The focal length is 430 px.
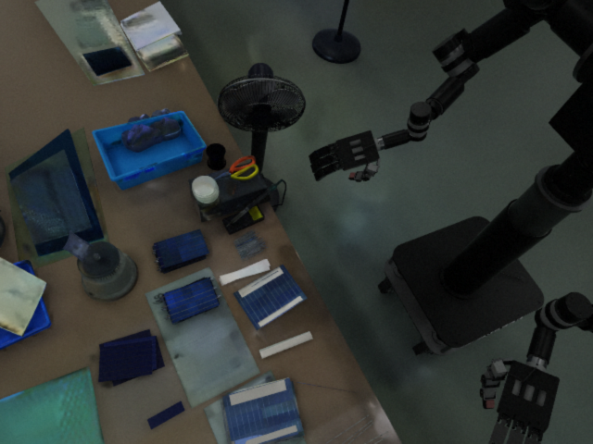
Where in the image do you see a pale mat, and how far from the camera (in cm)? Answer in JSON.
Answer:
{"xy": [201, 346], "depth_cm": 138.2}

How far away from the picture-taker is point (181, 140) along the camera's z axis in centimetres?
179.6

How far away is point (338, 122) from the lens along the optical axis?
2.98m

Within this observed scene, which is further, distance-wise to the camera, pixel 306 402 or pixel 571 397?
pixel 571 397

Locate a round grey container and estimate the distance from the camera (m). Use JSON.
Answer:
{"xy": [105, 269], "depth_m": 1.321}

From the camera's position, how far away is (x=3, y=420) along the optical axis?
3.993ft

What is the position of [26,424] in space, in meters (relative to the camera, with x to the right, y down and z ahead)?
(-0.769, 0.576, 1.219)

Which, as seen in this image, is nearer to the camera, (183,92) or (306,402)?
(306,402)

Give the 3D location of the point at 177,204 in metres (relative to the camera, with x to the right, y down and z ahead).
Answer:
(-0.456, -0.066, 1.641)

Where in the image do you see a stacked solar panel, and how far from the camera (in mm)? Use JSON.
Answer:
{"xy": [281, 413], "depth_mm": 1298}

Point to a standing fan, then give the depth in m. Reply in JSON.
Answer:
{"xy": [254, 93], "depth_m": 1.763}

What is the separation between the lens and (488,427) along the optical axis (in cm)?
207.2

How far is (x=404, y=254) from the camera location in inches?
80.78

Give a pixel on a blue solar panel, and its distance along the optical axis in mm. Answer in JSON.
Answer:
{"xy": [272, 299], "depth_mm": 1490}

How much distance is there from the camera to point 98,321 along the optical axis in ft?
4.55

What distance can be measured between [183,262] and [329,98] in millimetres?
2010

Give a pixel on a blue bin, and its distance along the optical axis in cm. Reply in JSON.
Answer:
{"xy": [148, 166], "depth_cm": 159.0}

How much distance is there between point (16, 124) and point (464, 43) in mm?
1754

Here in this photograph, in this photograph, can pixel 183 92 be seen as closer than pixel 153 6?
Yes

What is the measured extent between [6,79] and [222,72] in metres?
1.51

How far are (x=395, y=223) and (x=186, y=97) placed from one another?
1411 millimetres

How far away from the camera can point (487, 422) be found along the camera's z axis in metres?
2.08

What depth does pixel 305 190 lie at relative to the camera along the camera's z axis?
2661mm
